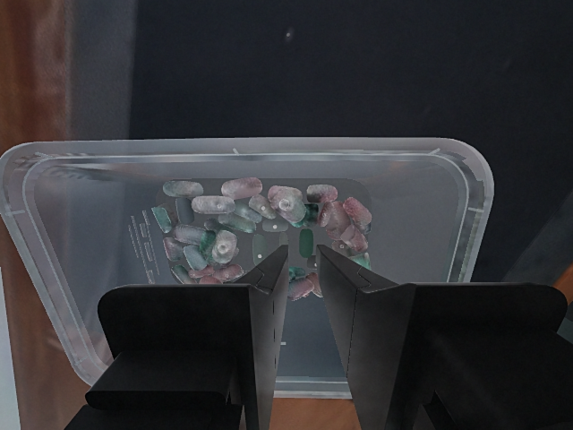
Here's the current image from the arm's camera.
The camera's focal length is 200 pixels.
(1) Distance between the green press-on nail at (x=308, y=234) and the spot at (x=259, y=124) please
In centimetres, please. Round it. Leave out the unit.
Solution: 7
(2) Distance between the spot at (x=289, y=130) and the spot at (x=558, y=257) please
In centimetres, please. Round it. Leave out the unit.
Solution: 19
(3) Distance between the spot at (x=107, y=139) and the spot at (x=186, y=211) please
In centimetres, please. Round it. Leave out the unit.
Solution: 6
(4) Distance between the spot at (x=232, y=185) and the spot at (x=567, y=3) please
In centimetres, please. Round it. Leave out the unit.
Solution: 18
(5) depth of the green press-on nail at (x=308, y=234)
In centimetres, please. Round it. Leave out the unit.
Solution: 12
